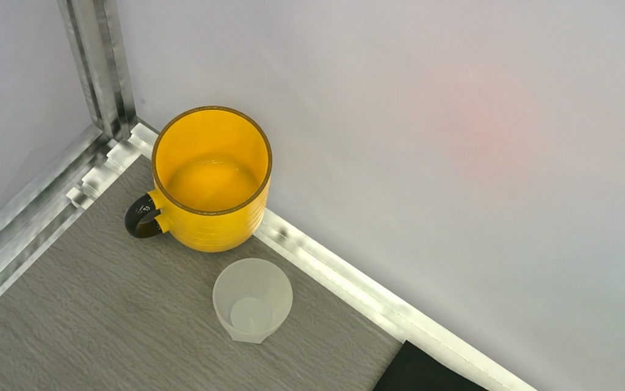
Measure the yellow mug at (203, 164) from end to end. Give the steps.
Physical size ≈ 11.2 cm
Endpoints: (188, 246), (215, 105)
Size in pixels = √((215 - 188)² + (246 - 105)²) = 144 px
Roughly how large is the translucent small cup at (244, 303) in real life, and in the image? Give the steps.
Physical size ≈ 5.7 cm
Endpoints: (221, 324), (283, 271)
Size in pixels = √((283 - 221)² + (324 - 271)²) = 82 px
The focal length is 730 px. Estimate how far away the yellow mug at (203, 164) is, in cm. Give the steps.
Depth = focal length · physical size / size in pixels = 730 · 11.2 / 144 = 56.8 cm
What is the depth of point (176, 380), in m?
0.545
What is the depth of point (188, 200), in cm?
60.1
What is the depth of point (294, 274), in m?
0.591
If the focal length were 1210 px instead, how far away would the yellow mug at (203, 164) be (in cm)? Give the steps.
Depth = focal length · physical size / size in pixels = 1210 · 11.2 / 144 = 94.1 cm
